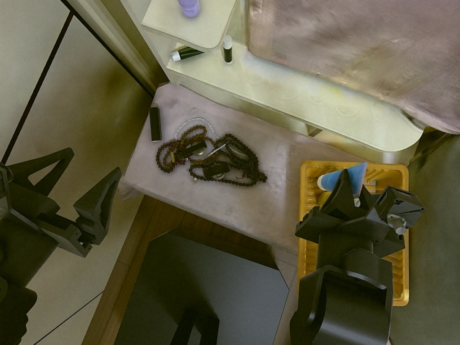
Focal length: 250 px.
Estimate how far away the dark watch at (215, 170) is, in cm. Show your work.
Real span ≈ 5.7 cm
Edges: (202, 170), (229, 171)
Span in pixels = √((229 − 202)² + (171 − 170)²) = 27 px
Distance from the camera = focal length × real span / span in pixels = 250 × 5.7 / 27 = 52.8 cm
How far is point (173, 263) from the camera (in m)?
1.04
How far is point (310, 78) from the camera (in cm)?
48.0
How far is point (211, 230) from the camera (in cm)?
128.8
